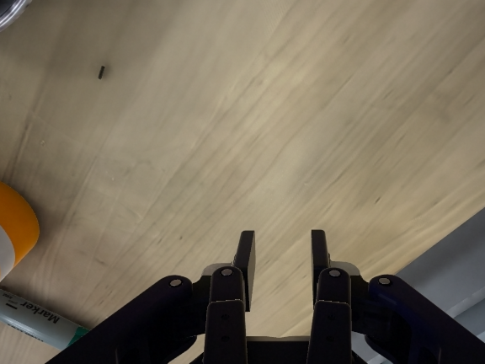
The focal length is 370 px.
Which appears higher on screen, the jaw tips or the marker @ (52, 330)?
In the 2D image, the jaw tips appear higher than the marker @ (52, 330).
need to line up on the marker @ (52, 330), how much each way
Move 175 millimeters left and 103 millimeters down.
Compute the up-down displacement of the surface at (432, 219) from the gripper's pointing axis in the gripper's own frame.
A correction of 1 millimeter up.
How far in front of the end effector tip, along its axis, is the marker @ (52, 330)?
It's 59 millimeters.
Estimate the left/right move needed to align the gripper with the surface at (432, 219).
It comes to 88 millimeters right.
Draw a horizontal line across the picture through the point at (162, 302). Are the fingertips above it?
Yes.
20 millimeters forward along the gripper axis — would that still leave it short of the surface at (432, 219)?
Yes
